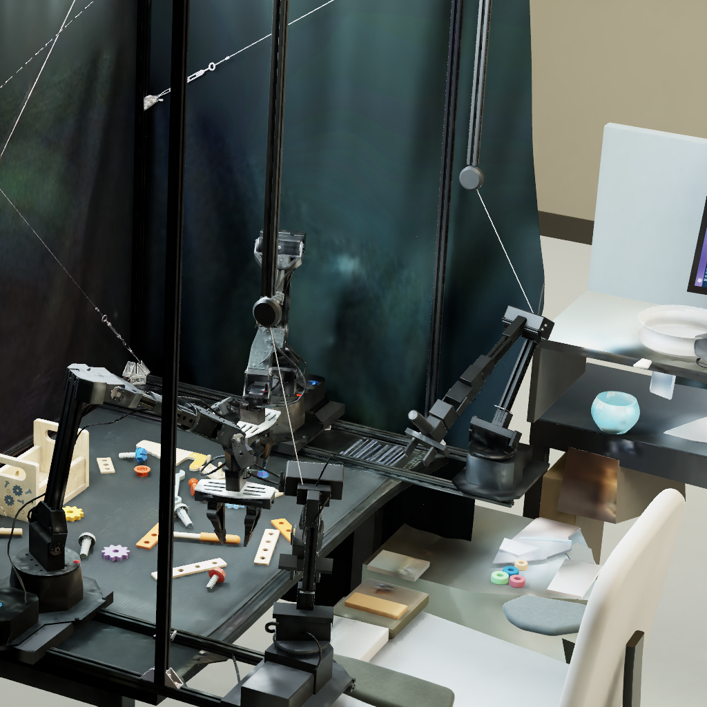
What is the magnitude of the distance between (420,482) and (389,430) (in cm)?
29.3

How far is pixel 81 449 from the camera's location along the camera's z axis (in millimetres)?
4405

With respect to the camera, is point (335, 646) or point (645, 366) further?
point (645, 366)

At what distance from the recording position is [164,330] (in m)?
3.443

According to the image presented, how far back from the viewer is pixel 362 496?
4475 millimetres

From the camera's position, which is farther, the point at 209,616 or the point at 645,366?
the point at 645,366

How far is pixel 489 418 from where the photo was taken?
4.701 metres

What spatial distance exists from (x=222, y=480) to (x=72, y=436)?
386 millimetres

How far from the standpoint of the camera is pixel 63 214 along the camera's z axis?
4570 mm

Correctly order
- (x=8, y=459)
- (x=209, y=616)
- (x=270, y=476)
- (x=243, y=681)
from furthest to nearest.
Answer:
(x=270, y=476) > (x=8, y=459) > (x=209, y=616) > (x=243, y=681)

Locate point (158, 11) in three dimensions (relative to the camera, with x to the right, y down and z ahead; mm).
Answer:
(-428, -751, 4678)

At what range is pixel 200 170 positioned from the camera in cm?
474.8

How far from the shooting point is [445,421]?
430.1cm

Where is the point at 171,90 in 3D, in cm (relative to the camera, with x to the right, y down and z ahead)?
(-28.2, -40.7, 329.8)

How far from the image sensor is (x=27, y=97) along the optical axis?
14.250 feet

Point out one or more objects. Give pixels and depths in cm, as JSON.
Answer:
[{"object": "white bowl", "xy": [659, 329], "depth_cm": 487.9}, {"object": "flat rectangular block", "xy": [405, 596], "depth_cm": 448.6}, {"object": "tan rectangular block", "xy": [369, 603], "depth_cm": 442.0}, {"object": "light blue container", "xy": [605, 408], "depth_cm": 482.8}]

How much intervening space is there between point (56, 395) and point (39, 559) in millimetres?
881

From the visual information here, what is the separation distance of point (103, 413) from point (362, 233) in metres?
0.722
